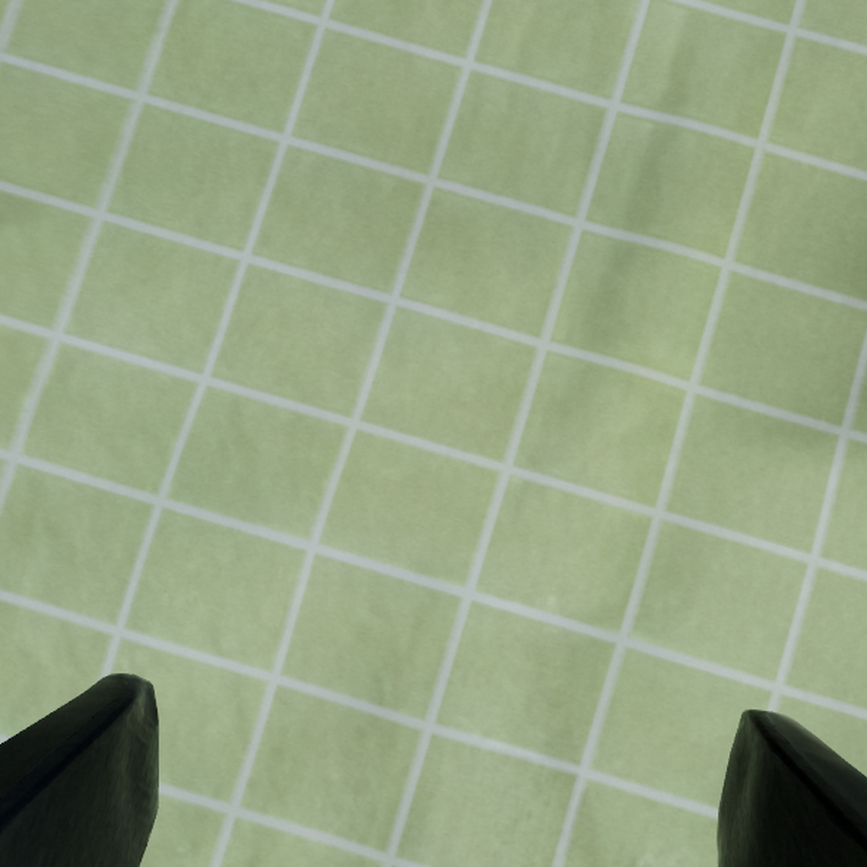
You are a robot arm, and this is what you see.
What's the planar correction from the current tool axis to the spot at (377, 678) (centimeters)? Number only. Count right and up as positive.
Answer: [-2.6, -6.2]
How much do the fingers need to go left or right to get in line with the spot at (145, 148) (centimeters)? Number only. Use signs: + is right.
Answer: -10.1
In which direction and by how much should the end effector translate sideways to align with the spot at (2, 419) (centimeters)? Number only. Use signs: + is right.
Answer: -14.0
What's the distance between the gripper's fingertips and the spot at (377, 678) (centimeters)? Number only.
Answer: 13.6
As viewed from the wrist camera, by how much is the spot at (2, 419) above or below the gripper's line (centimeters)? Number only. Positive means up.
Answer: +0.8
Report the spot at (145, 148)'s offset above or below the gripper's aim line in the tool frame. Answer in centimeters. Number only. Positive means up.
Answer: +8.7
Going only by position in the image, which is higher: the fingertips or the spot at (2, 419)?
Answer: the spot at (2, 419)
